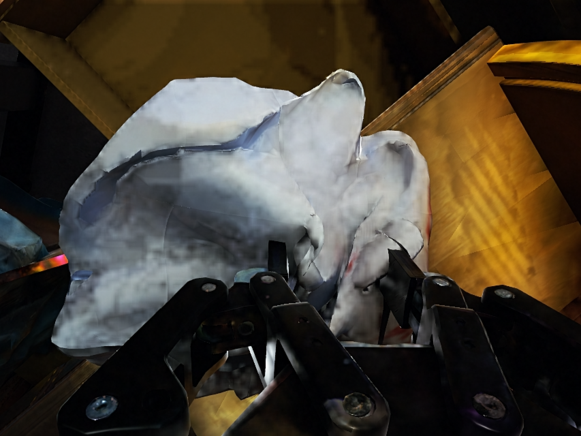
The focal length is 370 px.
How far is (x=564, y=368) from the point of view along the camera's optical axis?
0.344 ft

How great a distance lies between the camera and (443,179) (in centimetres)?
34.7

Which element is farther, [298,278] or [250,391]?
[250,391]

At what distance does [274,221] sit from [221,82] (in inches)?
2.88

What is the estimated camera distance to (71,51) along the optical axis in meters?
0.420

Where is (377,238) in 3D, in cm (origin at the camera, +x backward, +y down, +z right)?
(-16.7, 0.9, 3.9)

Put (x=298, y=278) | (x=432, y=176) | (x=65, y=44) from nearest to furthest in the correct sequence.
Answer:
(x=298, y=278)
(x=432, y=176)
(x=65, y=44)

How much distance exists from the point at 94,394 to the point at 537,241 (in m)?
0.417

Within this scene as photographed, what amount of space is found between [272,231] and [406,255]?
0.056m

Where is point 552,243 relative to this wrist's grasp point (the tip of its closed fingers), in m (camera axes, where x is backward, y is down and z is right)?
(-0.206, 0.008, 0.247)

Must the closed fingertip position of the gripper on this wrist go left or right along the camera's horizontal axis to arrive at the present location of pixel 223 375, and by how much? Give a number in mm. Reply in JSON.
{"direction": "left", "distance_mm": 56}

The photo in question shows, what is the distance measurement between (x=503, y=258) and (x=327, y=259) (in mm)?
293

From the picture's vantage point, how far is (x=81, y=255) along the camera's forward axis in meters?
0.182

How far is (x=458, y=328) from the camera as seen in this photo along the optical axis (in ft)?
0.310

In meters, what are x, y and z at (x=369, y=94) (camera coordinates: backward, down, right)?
(-0.477, -0.159, 0.102)

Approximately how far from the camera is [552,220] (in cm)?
36.9

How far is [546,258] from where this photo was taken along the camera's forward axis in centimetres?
38.2

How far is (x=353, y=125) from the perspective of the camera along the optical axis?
197 mm

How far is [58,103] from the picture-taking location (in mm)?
1008

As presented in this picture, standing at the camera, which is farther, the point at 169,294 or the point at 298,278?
the point at 169,294

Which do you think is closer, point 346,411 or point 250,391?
point 346,411

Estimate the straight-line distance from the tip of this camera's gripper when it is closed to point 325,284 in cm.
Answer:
1.5

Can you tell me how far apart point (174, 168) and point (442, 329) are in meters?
0.109

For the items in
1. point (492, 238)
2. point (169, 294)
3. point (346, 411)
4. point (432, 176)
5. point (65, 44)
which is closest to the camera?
point (346, 411)

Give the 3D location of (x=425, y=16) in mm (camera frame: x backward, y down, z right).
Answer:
(-373, -202, 135)

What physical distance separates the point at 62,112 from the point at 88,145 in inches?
4.15

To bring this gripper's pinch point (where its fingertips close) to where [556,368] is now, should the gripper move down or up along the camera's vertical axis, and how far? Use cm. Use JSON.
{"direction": "down", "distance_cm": 2.3}
